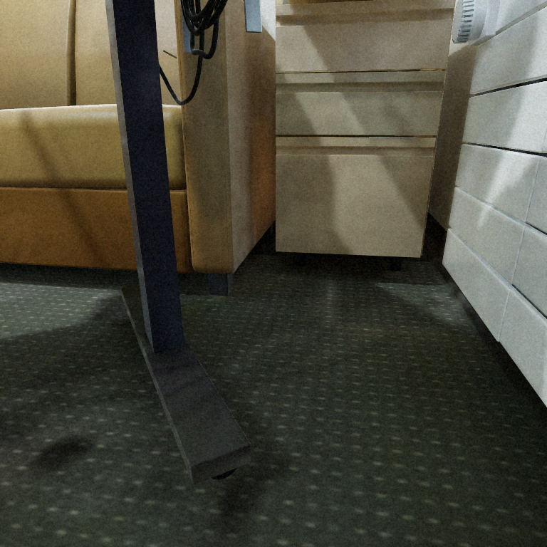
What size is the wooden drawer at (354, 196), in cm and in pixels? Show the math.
True span ~ 38.1 cm
Opposite edges: (275, 196), (427, 197)
Apparent span = sqrt((427 - 275)**2 + (197 - 196)**2) = 152 px
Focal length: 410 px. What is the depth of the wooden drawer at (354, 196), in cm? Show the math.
Distance = focal length * true span / apparent span = 410 * 38.1 / 152 = 102.8 cm
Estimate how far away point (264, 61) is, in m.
1.243
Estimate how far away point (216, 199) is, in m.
0.940
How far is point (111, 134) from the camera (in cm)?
93.5
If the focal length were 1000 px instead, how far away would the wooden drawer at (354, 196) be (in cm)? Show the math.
Distance = focal length * true span / apparent span = 1000 * 38.1 / 152 = 250.7 cm
